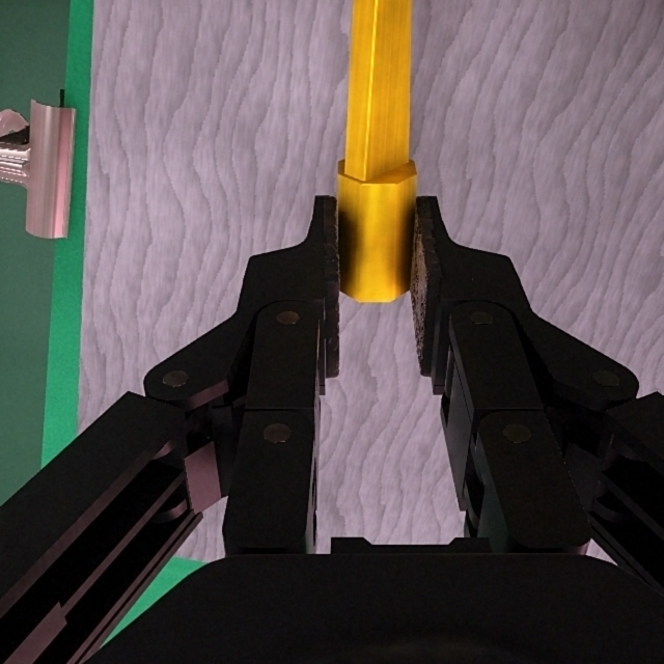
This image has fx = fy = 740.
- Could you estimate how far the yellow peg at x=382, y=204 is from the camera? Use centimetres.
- Around 14.6 cm.
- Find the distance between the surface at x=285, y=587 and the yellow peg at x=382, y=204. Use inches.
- Around 3.5 in.
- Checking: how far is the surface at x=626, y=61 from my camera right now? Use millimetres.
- Around 198 mm.
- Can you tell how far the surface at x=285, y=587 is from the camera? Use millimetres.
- Around 76 mm.
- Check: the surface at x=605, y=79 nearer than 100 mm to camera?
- Nope.
